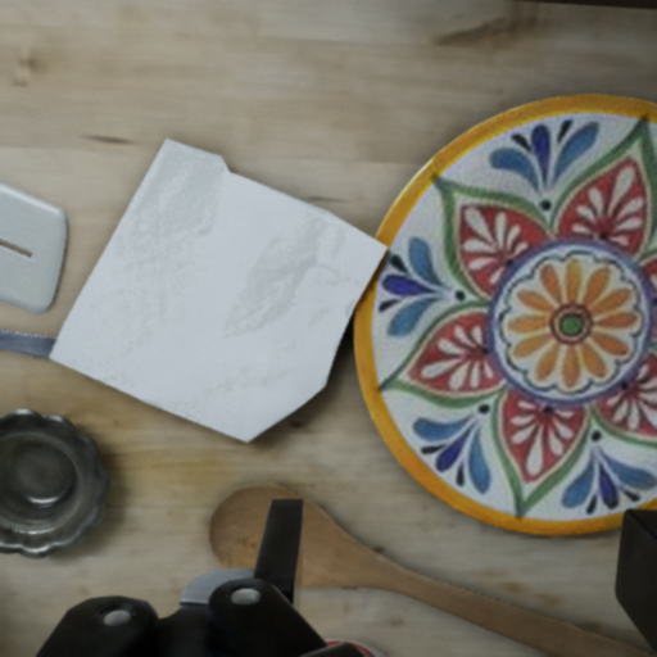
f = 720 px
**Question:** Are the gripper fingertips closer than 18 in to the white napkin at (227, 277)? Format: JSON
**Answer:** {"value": true}

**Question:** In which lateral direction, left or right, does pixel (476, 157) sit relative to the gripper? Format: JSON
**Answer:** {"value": "right"}

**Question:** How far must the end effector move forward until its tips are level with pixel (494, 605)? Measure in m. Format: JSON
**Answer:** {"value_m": 0.276}

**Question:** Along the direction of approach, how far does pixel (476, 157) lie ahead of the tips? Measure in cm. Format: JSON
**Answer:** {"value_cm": 26.6}

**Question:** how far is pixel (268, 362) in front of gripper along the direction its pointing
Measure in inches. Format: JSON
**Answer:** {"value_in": 10.0}

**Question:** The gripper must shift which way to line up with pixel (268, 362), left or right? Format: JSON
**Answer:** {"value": "left"}

